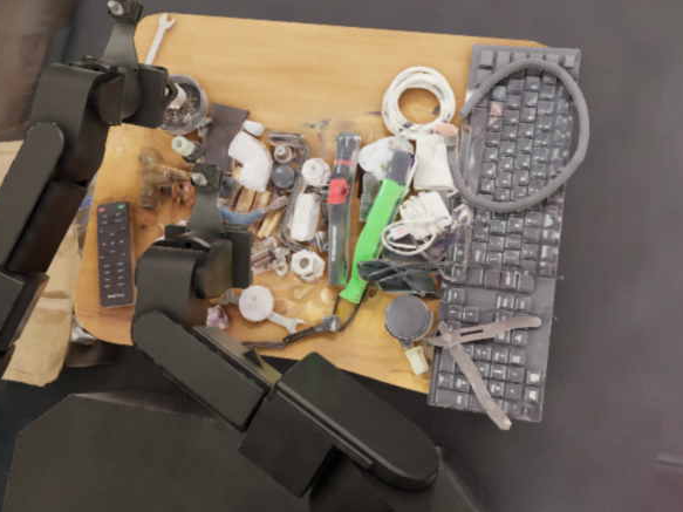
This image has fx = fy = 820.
<question>How far off is the dark remote control at column 111, row 274 from whoever took this picture?</question>
<answer>105.1 centimetres</answer>
<question>Work out how far the white pvc elbow at column 261, row 169 is from the dark remote control at column 111, row 274.</question>
<answer>23.9 centimetres</answer>
<question>Which is nearer to the camera, would you say: pixel column 280, row 0 or the white pvc elbow at column 261, row 169?</question>
<answer>the white pvc elbow at column 261, row 169</answer>
<question>How far into the scene is the riveted metal strips at column 512, row 322, counting from the camera?</question>
<answer>93.0 centimetres</answer>
<question>Give me the direct distance from the black gas lighter at column 350, row 151 to the riveted metal strips at column 512, row 322.</question>
<answer>28.1 centimetres</answer>
<question>How far is the black gas lighter at column 350, row 151 from where the picture was taken?</question>
<answer>99.7 centimetres</answer>
<question>What distance is there between pixel column 72, row 415 and pixel column 280, row 0?</question>
<answer>72.4 centimetres</answer>
<question>How far does pixel column 567, row 278 sit from pixel column 511, row 430?</question>
<answer>23.3 centimetres</answer>
